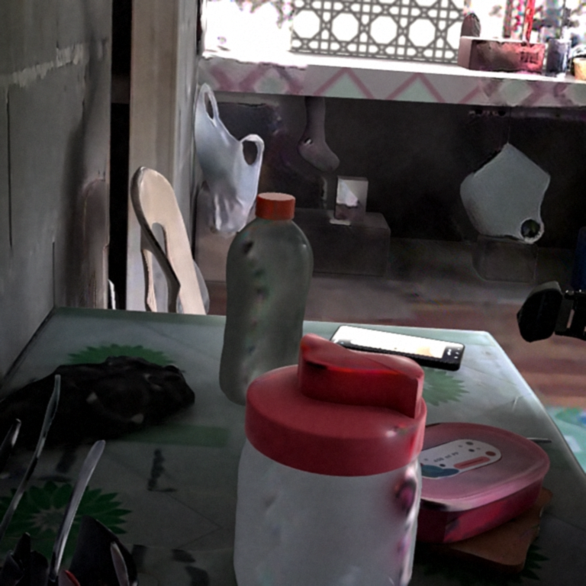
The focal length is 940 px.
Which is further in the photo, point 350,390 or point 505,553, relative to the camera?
point 505,553

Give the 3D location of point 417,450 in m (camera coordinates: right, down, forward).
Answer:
(0.050, 0.063, 0.378)

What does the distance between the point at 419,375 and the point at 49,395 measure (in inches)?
23.92

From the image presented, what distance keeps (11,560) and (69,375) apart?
599 millimetres

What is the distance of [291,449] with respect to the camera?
1.184ft

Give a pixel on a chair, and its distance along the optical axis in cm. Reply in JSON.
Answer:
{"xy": [149, 194], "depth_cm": 142.3}

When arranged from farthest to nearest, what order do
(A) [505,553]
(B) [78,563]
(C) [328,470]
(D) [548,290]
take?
(D) [548,290], (A) [505,553], (B) [78,563], (C) [328,470]

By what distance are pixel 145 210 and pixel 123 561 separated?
999mm

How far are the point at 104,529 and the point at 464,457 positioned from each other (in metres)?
0.463

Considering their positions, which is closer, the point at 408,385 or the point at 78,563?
the point at 408,385

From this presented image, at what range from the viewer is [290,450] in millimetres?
361

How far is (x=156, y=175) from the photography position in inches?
59.77

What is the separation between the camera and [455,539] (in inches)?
29.29

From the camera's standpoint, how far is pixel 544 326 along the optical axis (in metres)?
0.908

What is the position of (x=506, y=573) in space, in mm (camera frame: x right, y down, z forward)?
(164, 216, 726)

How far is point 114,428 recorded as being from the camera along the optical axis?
2.945 ft

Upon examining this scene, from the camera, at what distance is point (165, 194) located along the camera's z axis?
5.138ft

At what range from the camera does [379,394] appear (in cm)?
37.6
